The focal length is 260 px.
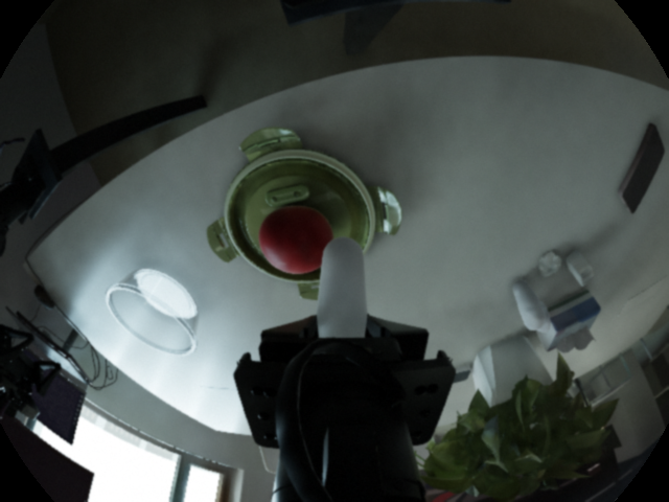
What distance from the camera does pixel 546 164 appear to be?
216mm

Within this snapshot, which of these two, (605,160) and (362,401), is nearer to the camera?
(362,401)

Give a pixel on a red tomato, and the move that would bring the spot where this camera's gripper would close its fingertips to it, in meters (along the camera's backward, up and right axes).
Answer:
(283, 229), offset (-0.011, 0.075, -0.048)

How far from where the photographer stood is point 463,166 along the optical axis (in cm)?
23.0

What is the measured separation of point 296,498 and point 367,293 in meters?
0.29

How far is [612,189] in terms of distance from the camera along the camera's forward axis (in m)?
0.22

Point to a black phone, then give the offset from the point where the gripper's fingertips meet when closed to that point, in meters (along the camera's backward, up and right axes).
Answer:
(621, 191), offset (-0.002, 0.146, 0.425)

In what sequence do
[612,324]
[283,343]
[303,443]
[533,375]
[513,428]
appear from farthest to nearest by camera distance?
1. [612,324]
2. [533,375]
3. [513,428]
4. [283,343]
5. [303,443]

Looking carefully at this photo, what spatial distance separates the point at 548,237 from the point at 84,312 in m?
0.99

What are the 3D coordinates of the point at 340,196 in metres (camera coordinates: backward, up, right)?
(-0.247, 0.053, 0.006)

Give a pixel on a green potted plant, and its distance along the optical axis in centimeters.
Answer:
[490, 415], 31.3 centimeters

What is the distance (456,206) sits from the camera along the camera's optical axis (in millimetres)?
258

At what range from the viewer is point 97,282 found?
0.36 metres

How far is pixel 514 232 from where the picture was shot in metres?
0.27

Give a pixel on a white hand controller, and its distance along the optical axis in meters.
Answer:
[343, 281], 0.160 meters

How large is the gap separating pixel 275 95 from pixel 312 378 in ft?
0.71

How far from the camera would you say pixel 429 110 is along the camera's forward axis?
199 mm

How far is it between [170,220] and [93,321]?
1.748 ft

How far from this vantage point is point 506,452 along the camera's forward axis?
25.2cm

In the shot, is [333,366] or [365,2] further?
[365,2]

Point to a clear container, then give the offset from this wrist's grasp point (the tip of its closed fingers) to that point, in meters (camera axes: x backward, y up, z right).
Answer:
[163,323], offset (-0.183, -0.075, -0.316)

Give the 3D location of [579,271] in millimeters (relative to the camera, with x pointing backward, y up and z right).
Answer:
(-264, -31, 368)
